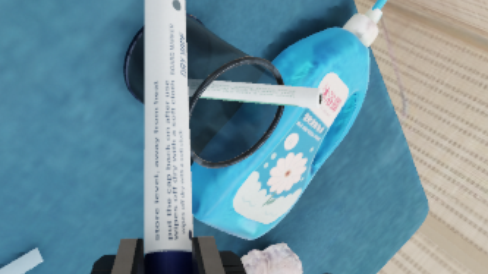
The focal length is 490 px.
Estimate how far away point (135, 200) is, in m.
0.475
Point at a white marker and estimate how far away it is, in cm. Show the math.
Location: (164, 6)
Edges: (145, 109), (189, 109)
Size in pixels = 189 - 145 = 44 px
Real size ~ 1.5 cm
Distance = focal length * real size / size in pixels = 490 * 1.5 / 44 = 16.7 cm
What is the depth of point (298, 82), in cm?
44.0
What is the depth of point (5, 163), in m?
0.373
